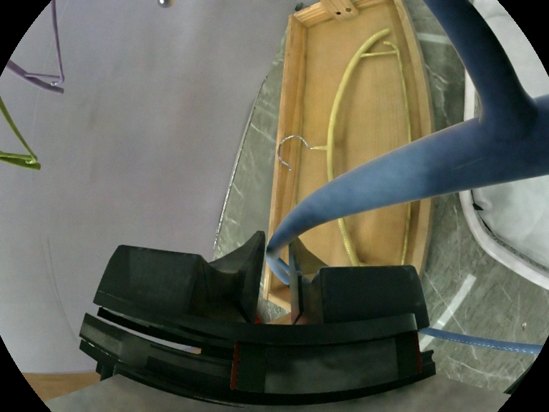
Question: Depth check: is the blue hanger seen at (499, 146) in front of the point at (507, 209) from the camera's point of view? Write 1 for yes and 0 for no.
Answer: 1

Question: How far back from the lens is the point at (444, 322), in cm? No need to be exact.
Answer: Around 18 cm

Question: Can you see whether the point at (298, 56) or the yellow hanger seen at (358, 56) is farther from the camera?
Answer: The point at (298, 56)

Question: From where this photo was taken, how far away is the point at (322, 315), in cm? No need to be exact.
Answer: Around 3 cm

